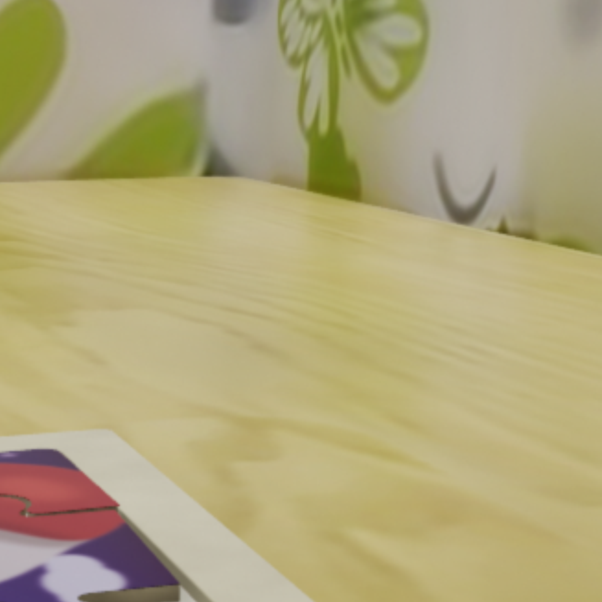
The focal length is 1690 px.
Prompt: Tell me the distance from the viewpoint to pixel (x=347, y=363).
Response: About 31.7 centimeters from the camera.

Prompt: Tell me the distance from the viewpoint to pixel (x=74, y=544).
Response: About 18.7 centimeters from the camera.

Prompt: Tell me the distance from the viewpoint to pixel (x=525, y=380).
Response: About 30.4 centimeters from the camera.

Prompt: Tell me the distance from the viewpoint to pixel (x=429, y=516).
Response: About 21.7 centimeters from the camera.

Prompt: Tell me the distance from the viewpoint to pixel (x=580, y=413).
Response: About 27.7 centimeters from the camera.

